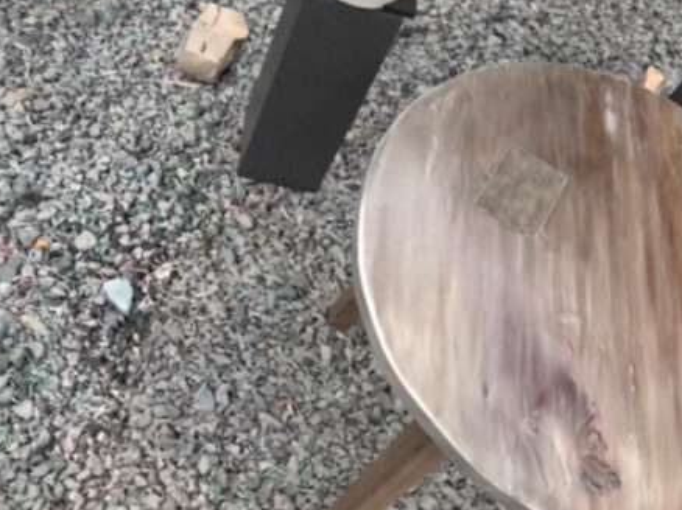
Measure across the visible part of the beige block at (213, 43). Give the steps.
Physical size ≈ 8.9 cm
Endpoints: (189, 28), (231, 55)
Size in pixels = √((231 − 189)² + (55 − 28)²) = 50 px
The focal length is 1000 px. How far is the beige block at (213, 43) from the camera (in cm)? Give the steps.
Distance from the camera = focal length × physical size / size in pixels = 1000 × 8.9 / 50 = 178.0 cm
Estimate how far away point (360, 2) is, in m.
1.34
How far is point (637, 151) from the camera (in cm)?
122.1
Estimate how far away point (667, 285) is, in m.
1.12
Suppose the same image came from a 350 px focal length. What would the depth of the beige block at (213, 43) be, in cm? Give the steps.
Distance from the camera = focal length × physical size / size in pixels = 350 × 8.9 / 50 = 62.3 cm
